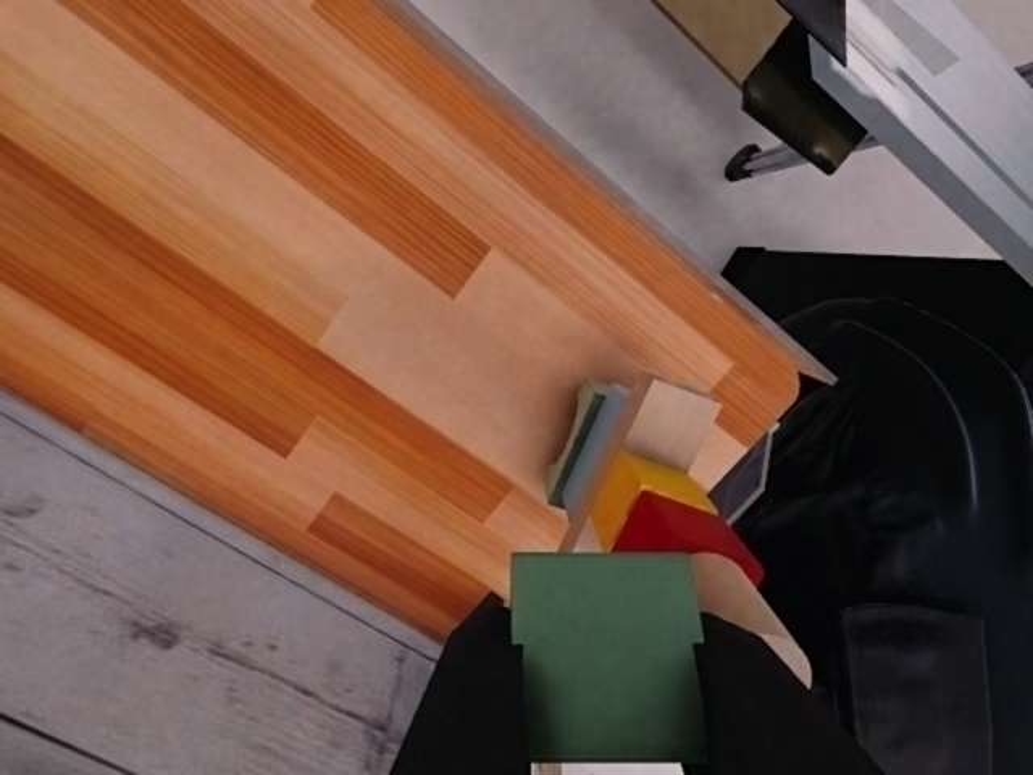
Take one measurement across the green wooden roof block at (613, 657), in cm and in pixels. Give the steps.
True span ≈ 2.5 cm
Edge pixels: (523, 657), (694, 657)
Span in the image = 694 − 523 = 171 px
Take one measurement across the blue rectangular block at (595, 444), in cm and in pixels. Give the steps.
True span ≈ 6.1 cm
Edge pixels: (565, 510), (622, 386)
Span in the image = √((622 − 565)² + (510 − 386)²) = 136 px
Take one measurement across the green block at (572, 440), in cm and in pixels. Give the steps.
True span ≈ 6.4 cm
Edge pixels: (549, 505), (595, 381)
Span in the image = √((595 − 549)² + (505 − 381)²) = 132 px
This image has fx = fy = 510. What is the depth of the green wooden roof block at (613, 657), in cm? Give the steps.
Depth = focal length × true span / span in the image = 510 × 2.5 / 171 = 7.5 cm
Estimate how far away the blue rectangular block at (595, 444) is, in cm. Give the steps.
Depth = focal length × true span / span in the image = 510 × 6.1 / 136 = 22.9 cm
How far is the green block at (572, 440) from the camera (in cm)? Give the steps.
Depth = focal length × true span / span in the image = 510 × 6.4 / 132 = 24.7 cm
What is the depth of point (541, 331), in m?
0.25
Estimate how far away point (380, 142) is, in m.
0.23
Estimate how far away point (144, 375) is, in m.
0.25
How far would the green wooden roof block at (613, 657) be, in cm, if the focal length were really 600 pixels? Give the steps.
Depth = focal length × true span / span in the image = 600 × 2.5 / 171 = 8.8 cm
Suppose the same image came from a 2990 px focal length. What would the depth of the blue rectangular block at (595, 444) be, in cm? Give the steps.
Depth = focal length × true span / span in the image = 2990 × 6.1 / 136 = 134.1 cm
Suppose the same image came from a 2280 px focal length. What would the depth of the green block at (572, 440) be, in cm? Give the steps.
Depth = focal length × true span / span in the image = 2280 × 6.4 / 132 = 110.5 cm
